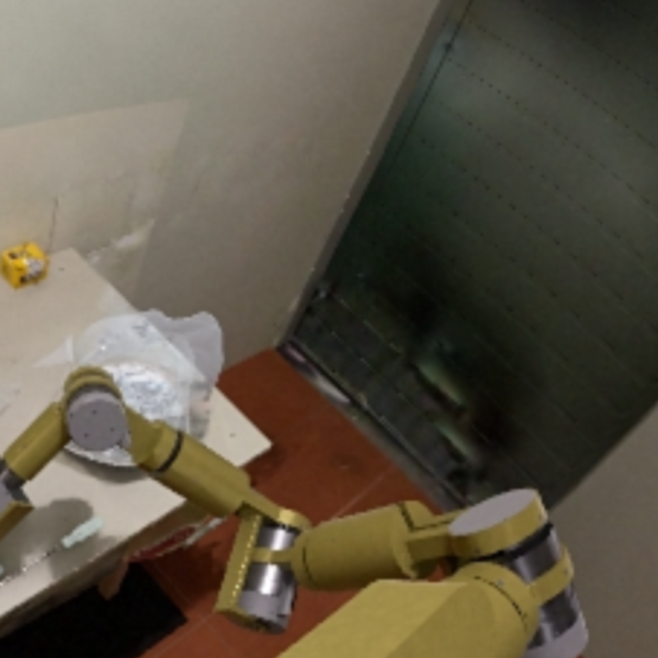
Q1. Camera distance of the point at (414, 53) in m?
A1. 1.99 metres

Q2. Please estimate how far the point at (467, 446) lies from the point at (414, 53). Measure in m.
A2. 1.31 metres

Q3. Which is nearer in depth, the point at (289, 551) or the point at (144, 109)?
A3. the point at (289, 551)

